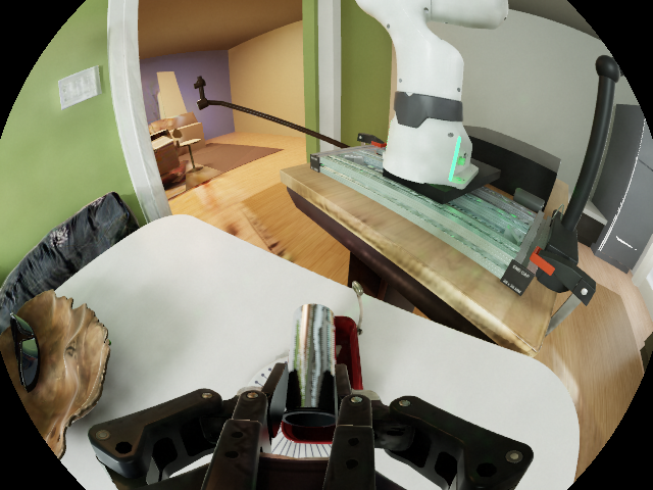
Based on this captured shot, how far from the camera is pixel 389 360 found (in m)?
0.193

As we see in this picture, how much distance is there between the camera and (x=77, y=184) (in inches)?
20.00

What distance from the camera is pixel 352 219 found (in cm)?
38.0

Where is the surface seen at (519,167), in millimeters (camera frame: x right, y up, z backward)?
(493, 196, -438)

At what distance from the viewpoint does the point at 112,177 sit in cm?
63.8

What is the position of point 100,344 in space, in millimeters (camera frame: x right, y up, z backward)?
(-220, -97, -140)

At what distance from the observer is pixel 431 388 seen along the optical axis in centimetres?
16.7

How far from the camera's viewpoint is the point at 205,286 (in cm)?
26.8

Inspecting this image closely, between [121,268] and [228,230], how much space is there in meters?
1.511

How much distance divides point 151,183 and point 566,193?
5.633 ft

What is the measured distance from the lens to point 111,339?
0.186 metres

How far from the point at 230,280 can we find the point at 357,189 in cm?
29.0

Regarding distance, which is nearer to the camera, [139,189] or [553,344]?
[139,189]

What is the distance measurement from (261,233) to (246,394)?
5.490ft

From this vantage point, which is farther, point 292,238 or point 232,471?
point 292,238

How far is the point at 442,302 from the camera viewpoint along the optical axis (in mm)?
285

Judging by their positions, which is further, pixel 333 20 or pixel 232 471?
pixel 333 20
